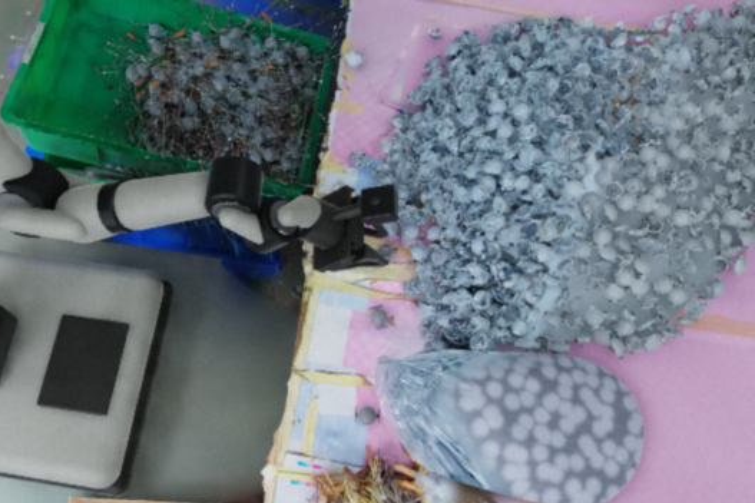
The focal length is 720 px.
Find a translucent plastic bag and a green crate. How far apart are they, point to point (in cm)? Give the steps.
Translucent plastic bag: pixel (462, 420), depth: about 87.4 cm
Green crate: pixel (102, 60), depth: about 146.4 cm
Difference across the image: about 85.8 cm
Depth difference = 146.4 - 87.4 = 59.0 cm
Distance = sqrt(difference across the image^2 + depth difference^2) = sqrt(85.8^2 + 59.0^2) = 104.1 cm
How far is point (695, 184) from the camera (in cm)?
98.8
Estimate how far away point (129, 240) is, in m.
1.801
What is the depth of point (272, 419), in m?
1.656
